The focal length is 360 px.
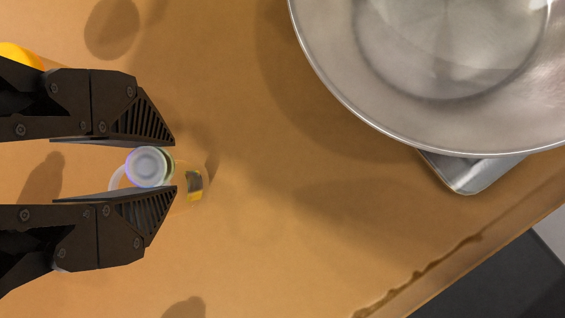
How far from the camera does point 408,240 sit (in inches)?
10.17

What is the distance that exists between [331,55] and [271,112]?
82mm

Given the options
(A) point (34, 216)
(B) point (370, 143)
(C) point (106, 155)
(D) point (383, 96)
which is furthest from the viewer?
(C) point (106, 155)

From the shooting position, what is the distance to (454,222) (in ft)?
0.832

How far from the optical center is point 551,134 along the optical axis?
0.563 feet

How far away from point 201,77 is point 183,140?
0.169 feet

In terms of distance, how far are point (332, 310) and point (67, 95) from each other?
8.89 inches

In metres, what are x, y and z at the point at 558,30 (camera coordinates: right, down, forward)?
(0.168, -0.078, 0.218)

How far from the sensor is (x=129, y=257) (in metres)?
0.152

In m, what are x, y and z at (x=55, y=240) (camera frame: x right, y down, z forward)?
(-0.071, 0.025, 0.113)

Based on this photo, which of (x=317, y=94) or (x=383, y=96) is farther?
(x=317, y=94)

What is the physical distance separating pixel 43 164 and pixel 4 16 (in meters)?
0.131

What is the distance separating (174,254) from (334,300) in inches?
5.11

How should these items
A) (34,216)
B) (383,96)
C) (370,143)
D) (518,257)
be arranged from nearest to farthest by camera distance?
1. (34,216)
2. (383,96)
3. (370,143)
4. (518,257)

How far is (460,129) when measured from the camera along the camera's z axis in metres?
0.199

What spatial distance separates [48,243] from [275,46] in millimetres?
210

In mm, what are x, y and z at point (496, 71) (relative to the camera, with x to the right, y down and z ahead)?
(137, -56, 229)

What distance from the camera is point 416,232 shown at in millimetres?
258

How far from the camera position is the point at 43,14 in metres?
0.308

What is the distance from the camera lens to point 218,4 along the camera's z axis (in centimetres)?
28.4

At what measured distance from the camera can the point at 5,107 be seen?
0.335 ft

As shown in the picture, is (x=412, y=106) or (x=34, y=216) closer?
(x=34, y=216)

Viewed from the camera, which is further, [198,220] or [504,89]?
[198,220]
